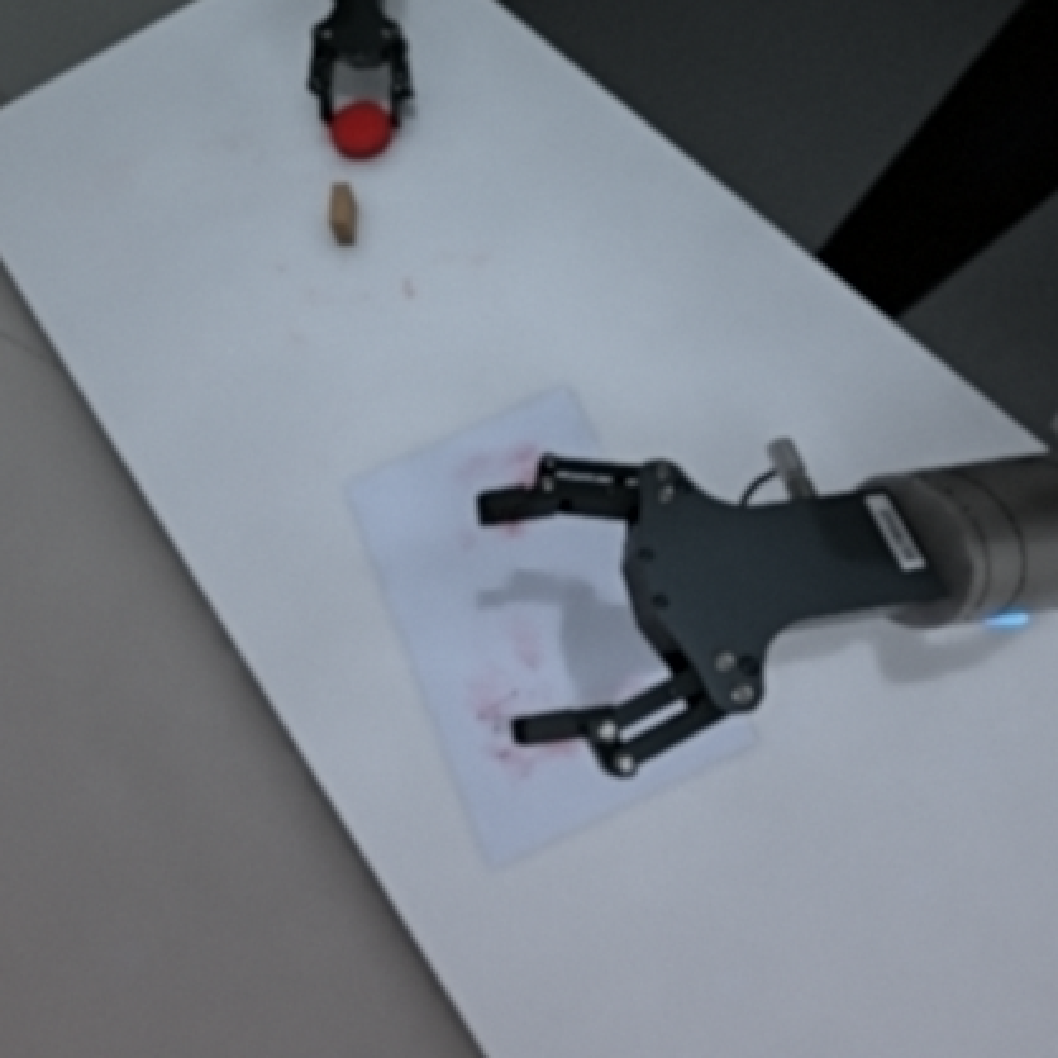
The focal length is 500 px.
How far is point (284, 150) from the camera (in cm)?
52.1
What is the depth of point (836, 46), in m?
1.471
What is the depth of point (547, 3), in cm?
159.4
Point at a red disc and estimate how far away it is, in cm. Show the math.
Pixel: (363, 120)
Endpoints: (332, 141), (389, 121)
Apparent size = sqrt((389 - 332)**2 + (141 - 121)**2) = 60 px
Physical size ~ 6.1 cm
Depth = focal length * physical size / apparent size = 500 * 6.1 / 60 = 50.8 cm
